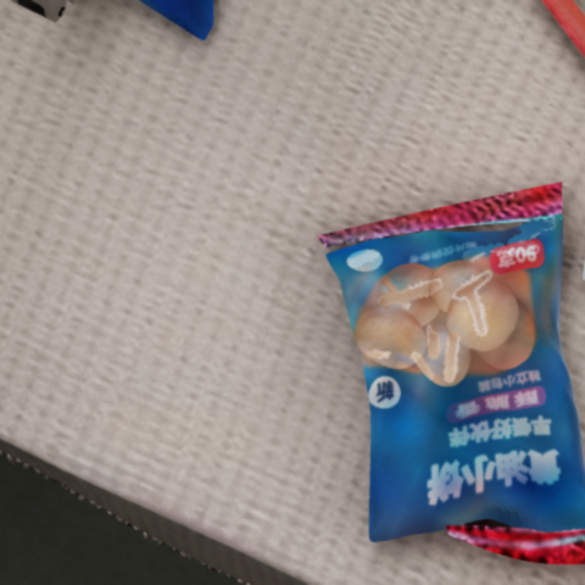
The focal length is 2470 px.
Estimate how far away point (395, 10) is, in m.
1.278
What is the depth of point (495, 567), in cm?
124.1
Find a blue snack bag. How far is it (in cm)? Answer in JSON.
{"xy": [472, 374], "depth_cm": 121.6}
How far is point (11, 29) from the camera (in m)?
1.273
